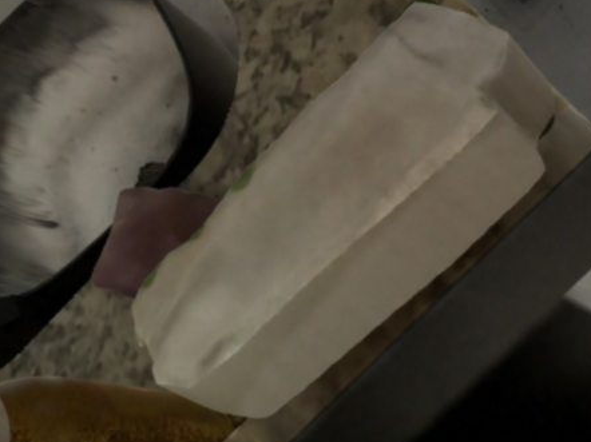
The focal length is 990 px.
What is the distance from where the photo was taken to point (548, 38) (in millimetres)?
1166

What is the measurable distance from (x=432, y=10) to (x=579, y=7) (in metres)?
0.851

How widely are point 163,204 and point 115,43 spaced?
11.50 inches

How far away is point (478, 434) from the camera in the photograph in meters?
0.558

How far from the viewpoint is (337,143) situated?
359mm

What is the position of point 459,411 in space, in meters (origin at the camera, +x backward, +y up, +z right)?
(-0.516, -0.100, 0.085)

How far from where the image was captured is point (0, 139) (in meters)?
0.833

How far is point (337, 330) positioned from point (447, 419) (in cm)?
17.4

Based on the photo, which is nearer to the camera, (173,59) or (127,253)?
(127,253)

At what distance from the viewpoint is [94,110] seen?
0.870 m

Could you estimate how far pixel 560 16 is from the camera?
45.86 inches

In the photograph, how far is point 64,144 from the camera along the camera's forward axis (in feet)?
2.875

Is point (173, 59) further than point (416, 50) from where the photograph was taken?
Yes

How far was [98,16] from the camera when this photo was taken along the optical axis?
2.616ft

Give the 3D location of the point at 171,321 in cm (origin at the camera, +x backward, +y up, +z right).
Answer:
(-38.1, -3.8, -4.6)

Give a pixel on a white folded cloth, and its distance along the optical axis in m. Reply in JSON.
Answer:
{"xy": [431, 91], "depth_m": 0.344}

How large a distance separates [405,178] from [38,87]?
22.12 inches

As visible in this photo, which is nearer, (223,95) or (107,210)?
(223,95)
